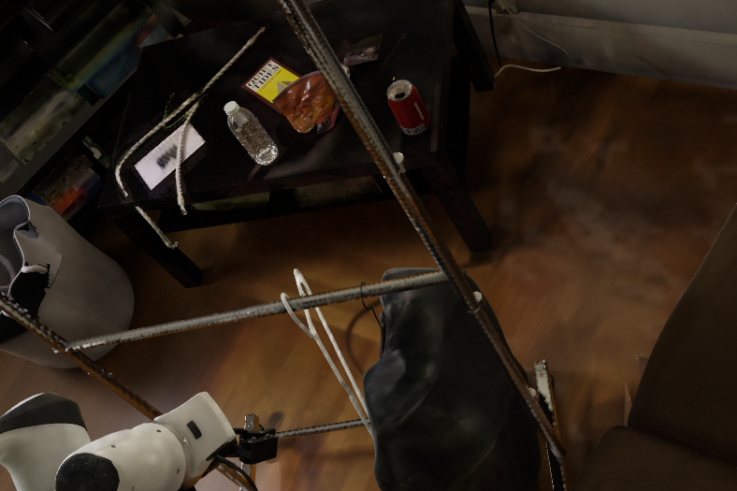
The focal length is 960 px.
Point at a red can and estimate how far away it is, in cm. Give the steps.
Pixel: (416, 122)
Edges: (394, 81), (421, 133)
Span in pixels = √((421 - 394)² + (133 - 81)²) = 59 px
Physical span ≈ 13.0 cm
Distance = focal length × physical span / span in pixels = 960 × 13.0 / 59 = 211.5 cm
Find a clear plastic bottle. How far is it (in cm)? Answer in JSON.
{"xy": [246, 134], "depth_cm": 217.5}
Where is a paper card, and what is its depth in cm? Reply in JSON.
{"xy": [154, 171], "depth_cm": 243.4}
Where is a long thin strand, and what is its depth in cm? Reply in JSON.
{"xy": [214, 79], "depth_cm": 250.9}
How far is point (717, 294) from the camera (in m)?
1.629
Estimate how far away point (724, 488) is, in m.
1.446
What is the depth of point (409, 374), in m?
1.470
